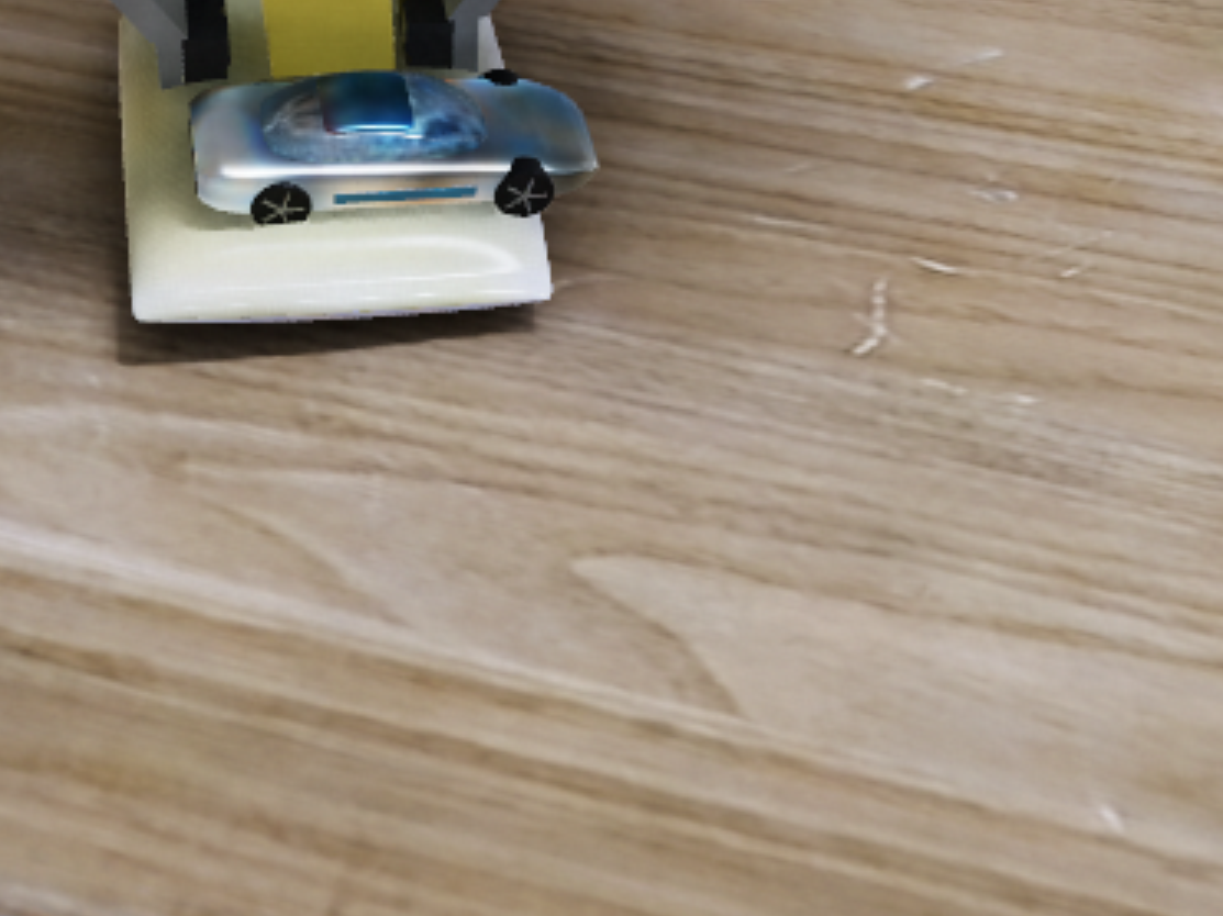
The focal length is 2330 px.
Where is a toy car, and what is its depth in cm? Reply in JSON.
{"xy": [314, 136], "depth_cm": 42.9}
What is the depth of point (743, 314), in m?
0.43
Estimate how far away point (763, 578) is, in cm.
39.1
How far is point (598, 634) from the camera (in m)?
0.38
